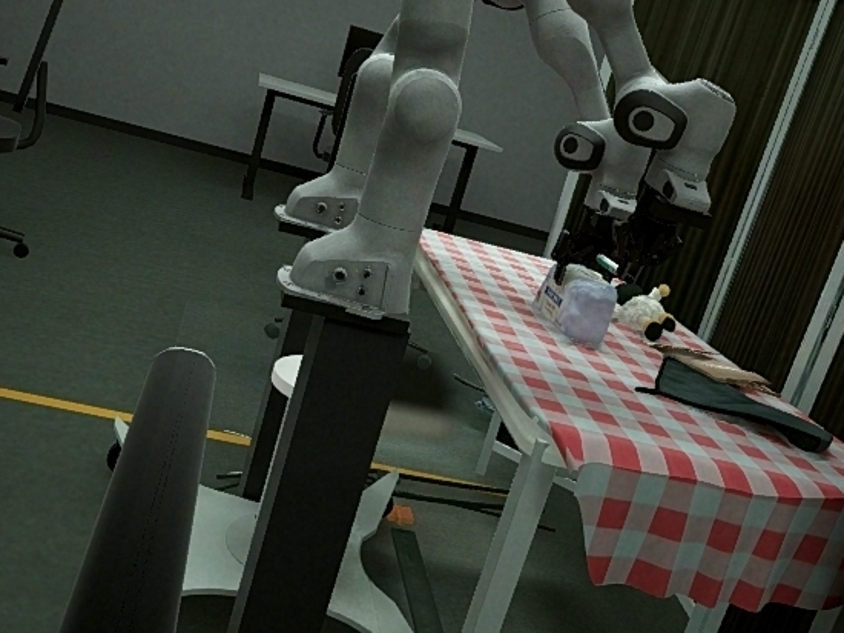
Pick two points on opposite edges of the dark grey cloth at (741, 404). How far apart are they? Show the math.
Real span ≈ 29.6 cm
Endpoints: (657, 375), (833, 437)
Span in pixels = sqrt((833 - 657)^2 + (437 - 375)^2) = 187 px
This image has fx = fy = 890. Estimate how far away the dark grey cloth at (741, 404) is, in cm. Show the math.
Distance = focal length * real span / span in pixels = 890 * 29.6 / 187 = 140.9 cm
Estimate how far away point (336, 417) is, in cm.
144.9
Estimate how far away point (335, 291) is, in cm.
140.5
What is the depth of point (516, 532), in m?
1.241
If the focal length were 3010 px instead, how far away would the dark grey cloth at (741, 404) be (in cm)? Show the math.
Distance = focal length * real span / span in pixels = 3010 * 29.6 / 187 = 476.4 cm
